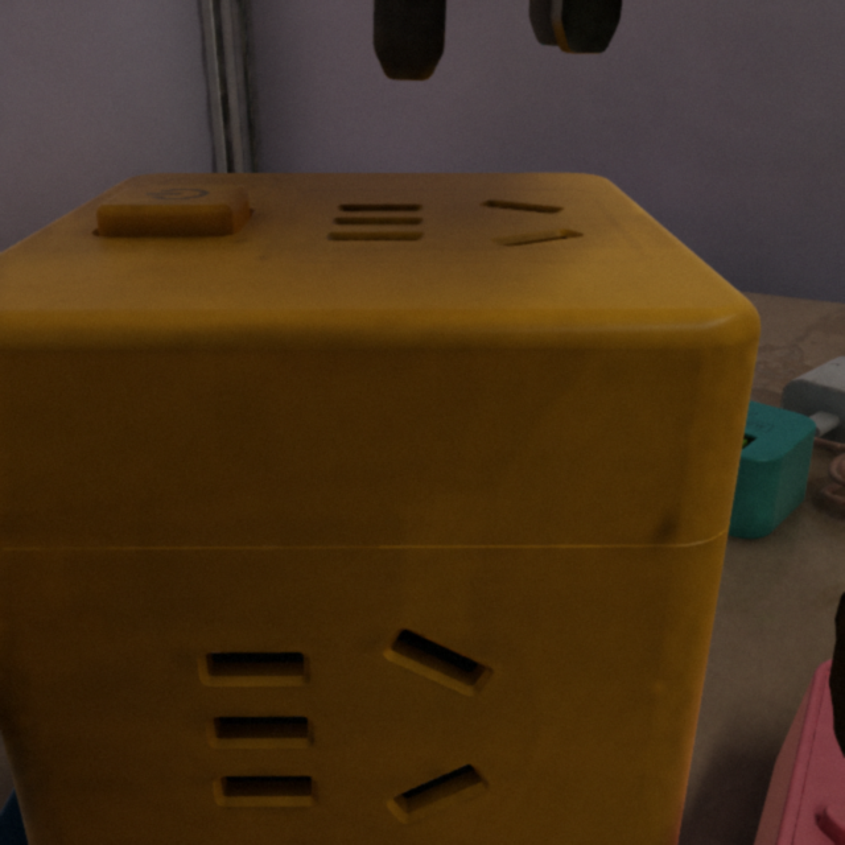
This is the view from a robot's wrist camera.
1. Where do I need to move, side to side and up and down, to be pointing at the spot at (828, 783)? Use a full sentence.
The gripper is lined up with the spot at (828, 783) once it moves 7.6 centimeters to the right and 6.3 centimeters down.
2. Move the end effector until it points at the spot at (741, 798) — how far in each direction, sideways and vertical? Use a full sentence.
Getting the TCP in line with the spot at (741, 798) takes 7.7 centimeters to the right and 9.5 centimeters down.
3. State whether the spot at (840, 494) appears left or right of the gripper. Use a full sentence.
With respect to the fingers, the spot at (840, 494) is located on the right.
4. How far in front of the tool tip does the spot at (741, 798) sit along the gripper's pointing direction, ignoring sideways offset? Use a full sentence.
For the fingertips to be even with the spot at (741, 798), the arm must advance 11.1 centimeters.
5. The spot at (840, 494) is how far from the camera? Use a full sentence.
The estimated depth of the spot at (840, 494) from the camera is 34.6 centimeters.
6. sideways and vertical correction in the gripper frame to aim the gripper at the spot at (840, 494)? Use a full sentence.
To center the spot at (840, 494) on the tool axis, the gripper moves 16.1 centimeters to the right and 6.9 centimeters down.
